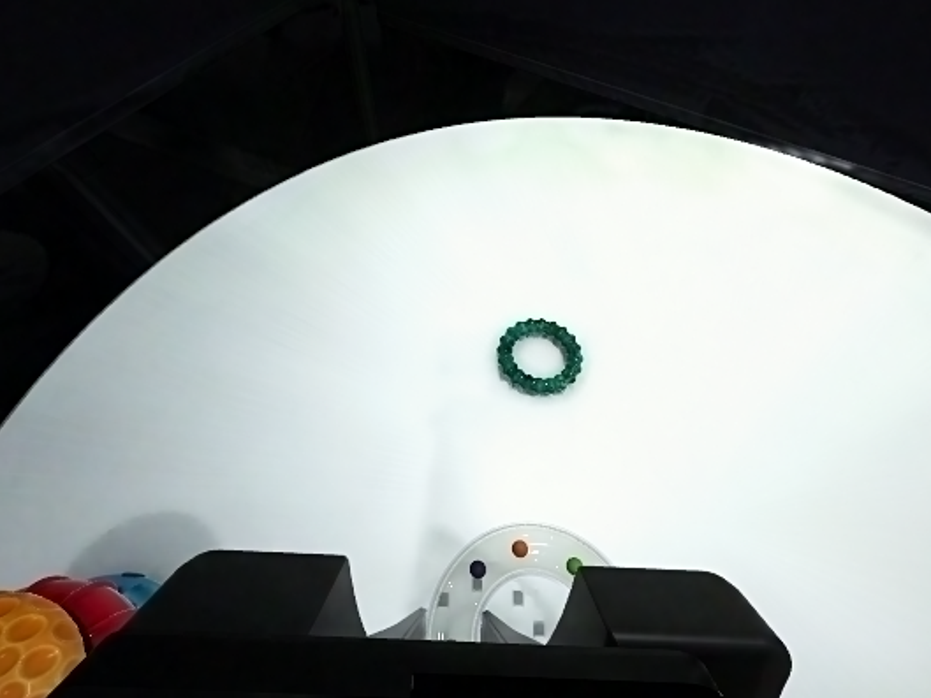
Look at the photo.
> How far in front of the end effector tip, along its axis, is the dark green ring at (513, 336)? Answer in millimetres.
169 mm more.
> How much should the hand move up or down, in its own frame, to line up with the dark green ring at (513, 336)? Answer in millimetres.
Just 78 mm up.
> Looking at the image, does the dark green ring at (513, 336) sit to the right of the end effector?
Yes
